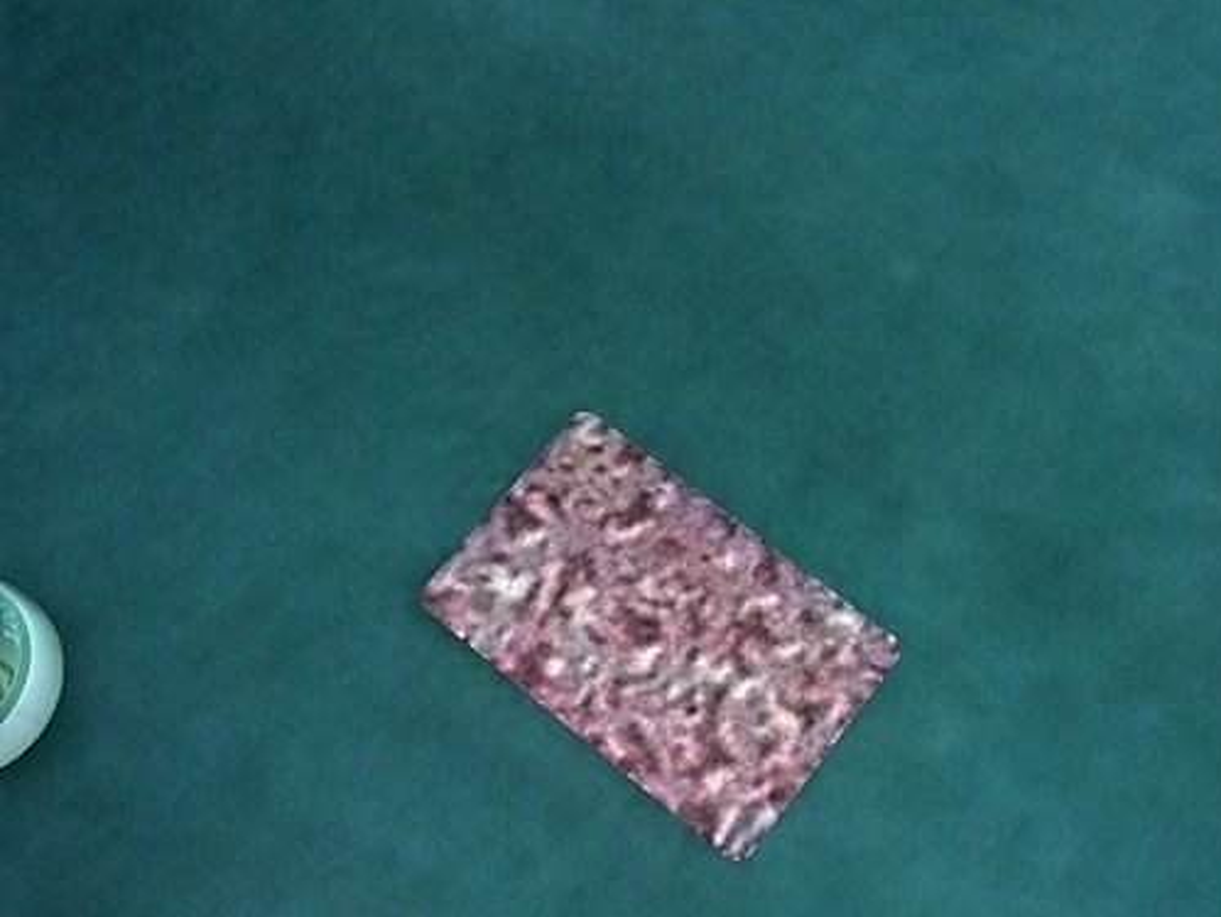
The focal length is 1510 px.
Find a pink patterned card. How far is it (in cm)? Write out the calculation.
Pixel: (626, 638)
Edges: (500, 498), (823, 757)
Span in the image = √((823 − 500)² + (757 − 498)²) = 414 px
Physical span ≈ 8.5 cm
Distance = focal length × physical span ÷ span in the image = 1510 × 8.5 ÷ 414 = 31.0 cm
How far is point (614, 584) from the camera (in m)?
0.308
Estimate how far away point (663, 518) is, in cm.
31.4
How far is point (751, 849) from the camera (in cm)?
29.3
